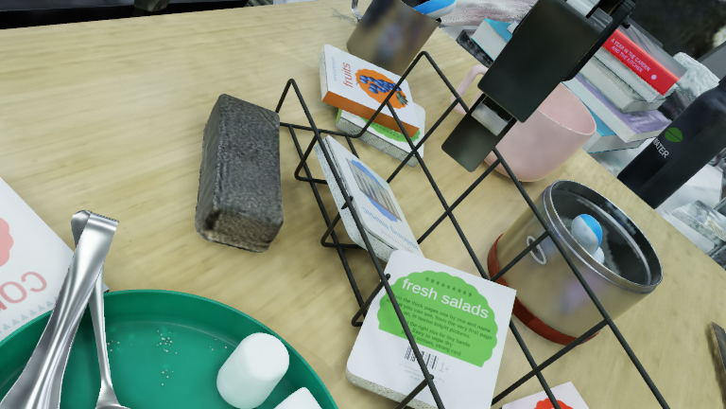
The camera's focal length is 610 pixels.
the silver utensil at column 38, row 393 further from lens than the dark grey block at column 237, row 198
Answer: no
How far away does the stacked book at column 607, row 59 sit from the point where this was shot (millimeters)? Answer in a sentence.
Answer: The depth of the stacked book at column 607, row 59 is 988 mm.
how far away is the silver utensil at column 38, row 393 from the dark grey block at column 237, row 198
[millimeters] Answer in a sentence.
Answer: Measured point to point, the dark grey block at column 237, row 198 and the silver utensil at column 38, row 393 are 163 mm apart.
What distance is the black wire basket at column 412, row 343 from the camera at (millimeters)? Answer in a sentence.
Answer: The range from the camera to the black wire basket at column 412, row 343 is 343 mm.
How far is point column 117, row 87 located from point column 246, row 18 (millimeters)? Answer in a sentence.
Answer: The direct distance between point column 117, row 87 and point column 246, row 18 works out to 211 mm.
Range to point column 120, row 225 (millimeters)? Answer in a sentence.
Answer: Point column 120, row 225 is at a depth of 366 mm.
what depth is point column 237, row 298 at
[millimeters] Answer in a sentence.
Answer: Point column 237, row 298 sits 373 mm from the camera.
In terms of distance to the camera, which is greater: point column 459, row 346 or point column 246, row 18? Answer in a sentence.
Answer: Out of point column 459, row 346 and point column 246, row 18, the one further from the camera is point column 246, row 18.
